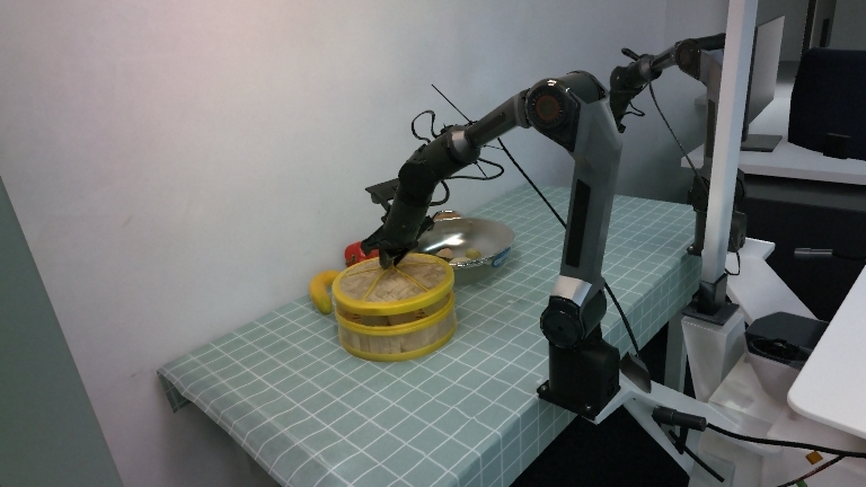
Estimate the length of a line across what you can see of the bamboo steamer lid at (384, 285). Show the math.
Physical size ≈ 21.7 cm
Edge pixels: (331, 291), (454, 278)
Size in the image = √((454 - 331)² + (291 - 278)²) = 124 px
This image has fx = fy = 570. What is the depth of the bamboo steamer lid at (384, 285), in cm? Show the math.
Distance = focal length · physical size / size in the image = 570 · 21.7 / 124 = 99.8 cm
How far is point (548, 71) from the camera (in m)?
1.820
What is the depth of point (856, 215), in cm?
157.2
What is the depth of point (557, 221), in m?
1.500
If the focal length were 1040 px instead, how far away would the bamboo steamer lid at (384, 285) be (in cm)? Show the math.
Distance = focal length · physical size / size in the image = 1040 · 21.7 / 124 = 182.0 cm
